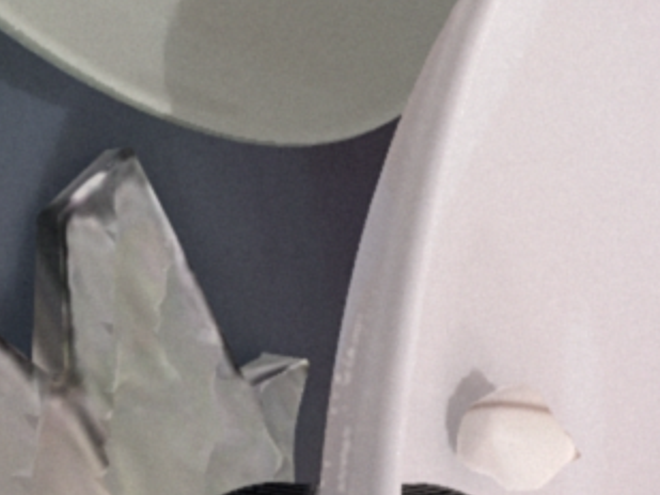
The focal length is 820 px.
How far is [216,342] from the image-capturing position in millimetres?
249

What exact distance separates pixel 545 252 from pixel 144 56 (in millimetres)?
142

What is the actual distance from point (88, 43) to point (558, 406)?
0.616 ft

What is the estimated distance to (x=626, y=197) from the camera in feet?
1.016

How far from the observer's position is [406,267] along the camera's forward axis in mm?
107

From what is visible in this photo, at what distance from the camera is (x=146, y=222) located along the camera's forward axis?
0.235 m

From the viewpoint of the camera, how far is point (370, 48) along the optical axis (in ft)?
0.889

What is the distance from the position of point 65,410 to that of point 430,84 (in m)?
0.136

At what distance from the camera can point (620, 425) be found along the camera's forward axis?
32.0cm

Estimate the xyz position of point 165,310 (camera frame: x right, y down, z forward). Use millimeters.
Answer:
(-50, 19, 250)

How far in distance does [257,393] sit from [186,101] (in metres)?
0.107

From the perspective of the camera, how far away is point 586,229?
29.2cm

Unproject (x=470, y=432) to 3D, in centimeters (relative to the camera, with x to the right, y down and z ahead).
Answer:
(3.4, 4.4, 19.8)

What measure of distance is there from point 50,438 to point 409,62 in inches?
6.30

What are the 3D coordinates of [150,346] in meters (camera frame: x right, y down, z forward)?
(-0.049, 0.027, 0.225)

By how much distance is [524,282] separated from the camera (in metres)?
0.249

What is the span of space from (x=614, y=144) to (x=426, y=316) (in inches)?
5.50

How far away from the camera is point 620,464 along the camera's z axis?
0.318m
